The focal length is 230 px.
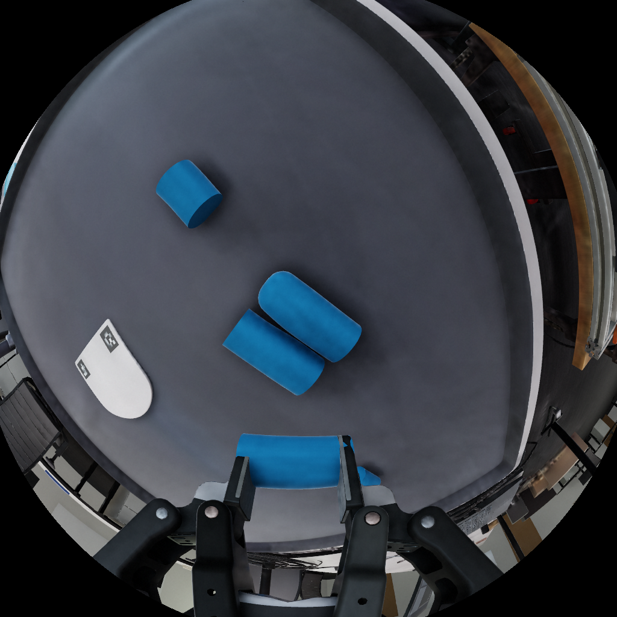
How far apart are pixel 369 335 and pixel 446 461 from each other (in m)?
0.23

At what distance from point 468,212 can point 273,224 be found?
0.13m

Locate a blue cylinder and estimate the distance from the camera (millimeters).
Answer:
(286, 308), 119 millimeters

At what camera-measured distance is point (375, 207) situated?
122 mm

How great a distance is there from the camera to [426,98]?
3.62 inches

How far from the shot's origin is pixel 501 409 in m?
0.18

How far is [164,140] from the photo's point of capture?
0.10 m

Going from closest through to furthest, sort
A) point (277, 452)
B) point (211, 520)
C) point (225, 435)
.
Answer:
1. point (211, 520)
2. point (277, 452)
3. point (225, 435)

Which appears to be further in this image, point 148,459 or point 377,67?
point 148,459

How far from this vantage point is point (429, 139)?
10.6 cm

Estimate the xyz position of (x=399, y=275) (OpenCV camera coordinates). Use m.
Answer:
(0.057, -0.021, 0.135)

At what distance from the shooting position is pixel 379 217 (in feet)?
0.41

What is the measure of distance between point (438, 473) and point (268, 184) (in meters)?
0.36

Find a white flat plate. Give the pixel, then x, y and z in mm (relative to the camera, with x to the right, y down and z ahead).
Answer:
(105,365), at (-202, 57, 157)

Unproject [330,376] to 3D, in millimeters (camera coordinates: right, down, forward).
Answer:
(16, 48, 157)

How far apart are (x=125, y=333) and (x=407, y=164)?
247 millimetres

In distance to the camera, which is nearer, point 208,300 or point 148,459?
point 208,300

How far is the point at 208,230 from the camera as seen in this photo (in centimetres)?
12.6

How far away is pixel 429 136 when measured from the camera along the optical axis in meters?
0.10
